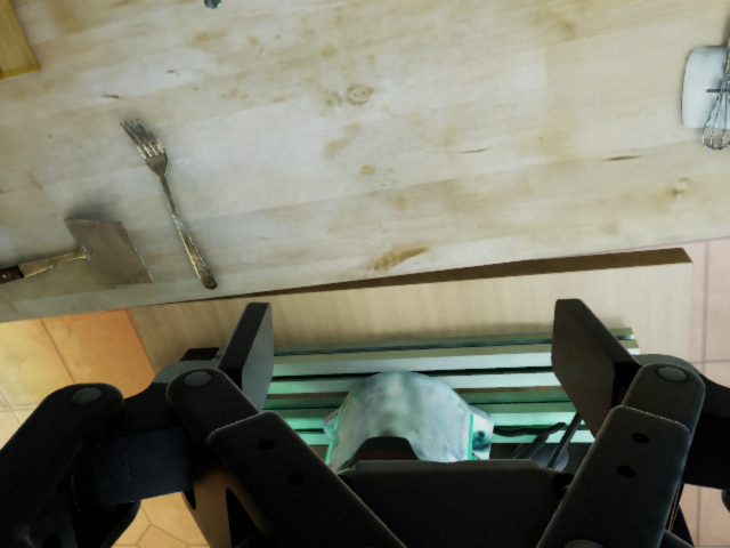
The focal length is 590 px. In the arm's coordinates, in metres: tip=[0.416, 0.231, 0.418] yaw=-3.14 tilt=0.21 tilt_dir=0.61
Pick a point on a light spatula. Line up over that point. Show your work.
Light spatula: at (696, 75)
Spot straight below the gripper: (459, 74)
Error right in the image ≈ 0.189 m
Error up in the image ≈ 0.006 m
Image right, in the arm's axes = (cos(yaw), sin(yaw)) = (cos(-3.14), sin(-3.14)) = (-1.000, -0.002)
Image up, in the arm's axes = (-sin(yaw), cos(yaw)) = (0.002, -1.000)
Move = error right * image right + error up * image up = 0.189 * (-1.000, -0.002) + 0.006 * (0.002, -1.000) = (-0.189, -0.006) m
New position = tip + move = (0.416, 0.231) + (-0.189, -0.006) = (0.227, 0.225) m
Distance to move = sqrt((-0.189)^2 + (-0.006)^2) = 0.189 m
Lined up already (within 0.02 m)? 0.189 >= 0.02, so no
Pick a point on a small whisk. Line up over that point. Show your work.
Small whisk: at (728, 73)
Spot straight below the gripper: (459, 74)
Error right in the image ≈ 0.210 m
Error up in the image ≈ 0.010 m
Image right, in the arm's axes = (cos(yaw), sin(yaw)) = (cos(-3.14), sin(-3.14)) = (-1.000, -0.002)
Image up, in the arm's axes = (-sin(yaw), cos(yaw)) = (0.002, -1.000)
Move = error right * image right + error up * image up = 0.210 * (-1.000, -0.002) + 0.010 * (0.002, -1.000) = (-0.210, -0.010) m
New position = tip + move = (0.416, 0.231) + (-0.210, -0.010) = (0.206, 0.221) m
Distance to move = sqrt((-0.210)^2 + (-0.010)^2) = 0.210 m
Lined up already (within 0.02 m)? 0.210 >= 0.02, so no
